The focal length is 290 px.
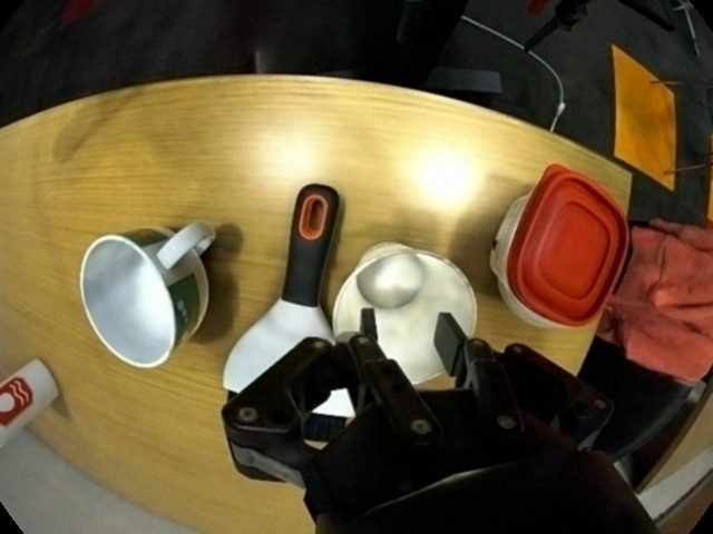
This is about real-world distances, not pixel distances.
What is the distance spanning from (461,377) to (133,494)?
0.84 metres

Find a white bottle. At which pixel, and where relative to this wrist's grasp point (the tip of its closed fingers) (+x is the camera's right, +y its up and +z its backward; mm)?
(46, 384), offset (-626, -193, -134)

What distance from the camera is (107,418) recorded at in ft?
1.12

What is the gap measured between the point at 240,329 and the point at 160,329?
90 millimetres

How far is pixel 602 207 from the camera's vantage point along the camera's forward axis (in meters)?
0.17

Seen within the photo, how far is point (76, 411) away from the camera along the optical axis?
34.9 cm

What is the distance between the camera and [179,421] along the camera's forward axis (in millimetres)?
328

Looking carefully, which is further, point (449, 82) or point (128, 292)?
point (449, 82)

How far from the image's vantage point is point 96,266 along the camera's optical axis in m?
0.20

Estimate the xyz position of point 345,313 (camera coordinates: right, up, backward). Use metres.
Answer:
(-0.007, -0.032, -0.201)

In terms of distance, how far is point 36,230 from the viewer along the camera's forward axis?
259 millimetres

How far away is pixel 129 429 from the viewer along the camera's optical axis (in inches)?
13.55

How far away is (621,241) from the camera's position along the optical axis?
17.8cm

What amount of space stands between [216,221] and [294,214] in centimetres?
8.7

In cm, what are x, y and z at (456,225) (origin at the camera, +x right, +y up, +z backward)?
(9.2, 3.9, -25.9)

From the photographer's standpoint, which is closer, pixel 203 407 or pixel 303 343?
pixel 303 343

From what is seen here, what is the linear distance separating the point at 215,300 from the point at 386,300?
17.4 cm

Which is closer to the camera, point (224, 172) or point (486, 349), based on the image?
point (486, 349)

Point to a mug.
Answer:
(160, 298)
